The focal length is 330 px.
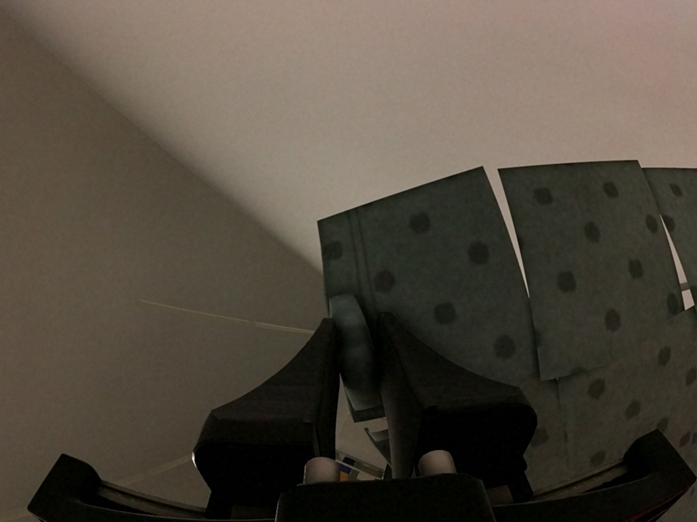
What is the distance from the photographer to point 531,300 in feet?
0.348

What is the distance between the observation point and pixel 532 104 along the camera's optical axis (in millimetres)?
356

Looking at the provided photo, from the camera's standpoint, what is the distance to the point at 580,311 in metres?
0.099

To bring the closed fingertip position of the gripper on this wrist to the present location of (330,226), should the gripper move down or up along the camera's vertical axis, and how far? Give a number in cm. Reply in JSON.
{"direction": "up", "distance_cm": 4.4}

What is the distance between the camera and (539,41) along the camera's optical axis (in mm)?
260

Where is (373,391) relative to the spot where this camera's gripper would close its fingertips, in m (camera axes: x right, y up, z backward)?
(0.006, -0.016, 0.010)

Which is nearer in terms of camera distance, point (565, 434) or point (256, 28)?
point (565, 434)

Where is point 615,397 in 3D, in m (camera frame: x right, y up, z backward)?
(0.105, -0.054, -0.091)

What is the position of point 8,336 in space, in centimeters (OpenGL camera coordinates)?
(-127.8, -28.4, -73.0)

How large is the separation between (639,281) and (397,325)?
103 millimetres

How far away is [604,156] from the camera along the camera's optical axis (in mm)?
362

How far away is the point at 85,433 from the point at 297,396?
6.441 feet

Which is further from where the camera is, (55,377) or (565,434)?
(55,377)

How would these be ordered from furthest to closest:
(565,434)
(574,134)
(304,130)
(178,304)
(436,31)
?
(178,304) → (304,130) → (574,134) → (436,31) → (565,434)

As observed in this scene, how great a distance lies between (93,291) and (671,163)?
1788 millimetres

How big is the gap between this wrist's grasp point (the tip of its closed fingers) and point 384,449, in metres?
0.047

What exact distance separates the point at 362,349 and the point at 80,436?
6.387 ft

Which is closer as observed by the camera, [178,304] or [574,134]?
[574,134]

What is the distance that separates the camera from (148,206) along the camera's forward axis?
4.242 ft

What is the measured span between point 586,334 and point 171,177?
5.342 feet

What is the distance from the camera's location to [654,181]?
10.7 cm

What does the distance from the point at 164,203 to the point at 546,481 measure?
1647 mm

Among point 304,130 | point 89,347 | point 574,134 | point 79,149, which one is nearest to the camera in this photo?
point 574,134

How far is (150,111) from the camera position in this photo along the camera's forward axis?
875mm

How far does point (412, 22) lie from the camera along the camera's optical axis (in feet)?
1.038

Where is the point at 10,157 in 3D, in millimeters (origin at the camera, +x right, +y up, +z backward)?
(-1087, 331, -607)

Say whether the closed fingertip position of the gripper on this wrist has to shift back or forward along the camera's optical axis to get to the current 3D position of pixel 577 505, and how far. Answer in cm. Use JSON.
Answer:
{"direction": "back", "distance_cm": 8.7}
